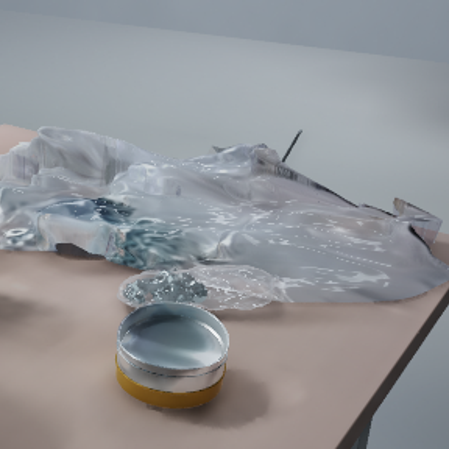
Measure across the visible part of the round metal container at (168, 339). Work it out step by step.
Real size ≈ 8.4 cm
Opposite edges: (116, 339), (228, 339)
Size in pixels = 228 − 116 = 112 px
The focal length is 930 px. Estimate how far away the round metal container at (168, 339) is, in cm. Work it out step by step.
Distance = focal length × real size / size in pixels = 930 × 8.4 / 112 = 69.8 cm
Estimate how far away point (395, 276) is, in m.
0.886
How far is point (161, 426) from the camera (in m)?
0.649
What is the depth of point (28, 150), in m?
1.020
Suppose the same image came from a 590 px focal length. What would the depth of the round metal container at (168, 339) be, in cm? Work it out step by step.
Distance = focal length × real size / size in pixels = 590 × 8.4 / 112 = 44.2 cm
